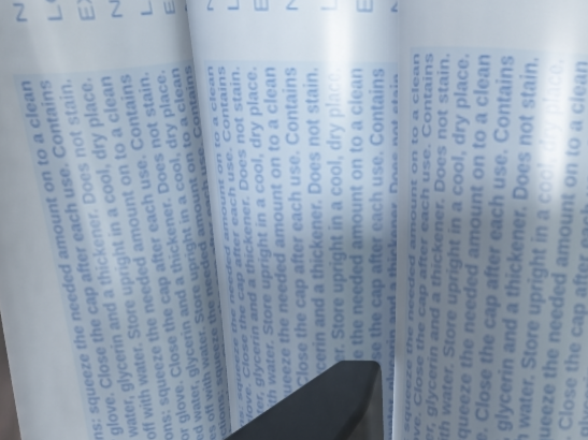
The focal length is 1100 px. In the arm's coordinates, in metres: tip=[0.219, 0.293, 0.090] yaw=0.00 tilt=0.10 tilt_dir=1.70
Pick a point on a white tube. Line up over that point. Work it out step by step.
White tube: pixel (493, 41)
Spot straight below the gripper: (516, 319)
Offset right in the image ≈ -0.004 m
Offset up in the image ≈ 0.034 m
Image right, in the arm's axes = (cos(yaw), sin(yaw)) = (cos(0.00), sin(0.00)) = (1.000, 0.000)
Image up, in the arm's axes = (-sin(yaw), cos(yaw)) = (0.000, 1.000)
Move = offset right × image right + offset up × image up = -0.004 × (1.000, 0.000) + 0.034 × (0.000, 1.000) = (-0.004, 0.034) m
Goal = tip + move = (0.219, 0.293) + (-0.004, 0.034) = (0.215, 0.327) m
Length of the move = √((-0.004)² + 0.034²) = 0.034 m
Lined up already (within 0.02 m)? 0.034 ≥ 0.02, so no
